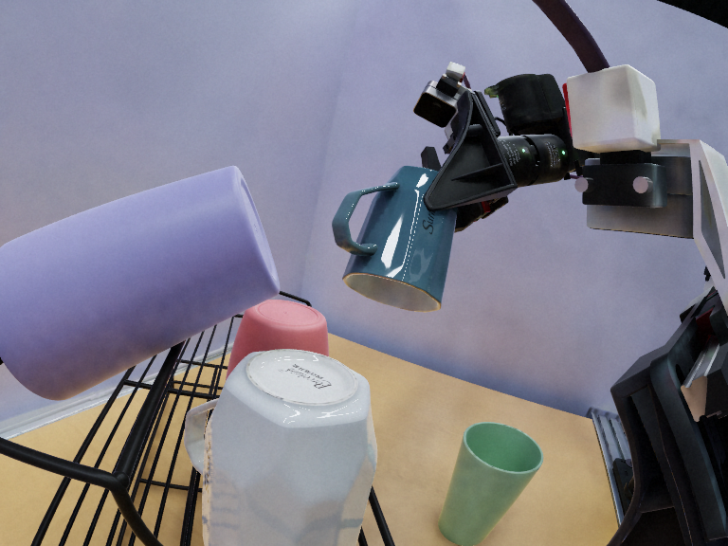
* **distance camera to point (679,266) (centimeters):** 59
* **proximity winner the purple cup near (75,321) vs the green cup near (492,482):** purple cup
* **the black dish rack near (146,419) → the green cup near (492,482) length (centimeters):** 30
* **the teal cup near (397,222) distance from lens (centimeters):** 29
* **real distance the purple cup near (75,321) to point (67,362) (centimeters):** 2
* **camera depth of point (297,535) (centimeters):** 12
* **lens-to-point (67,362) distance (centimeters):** 12
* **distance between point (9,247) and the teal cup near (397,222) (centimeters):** 25
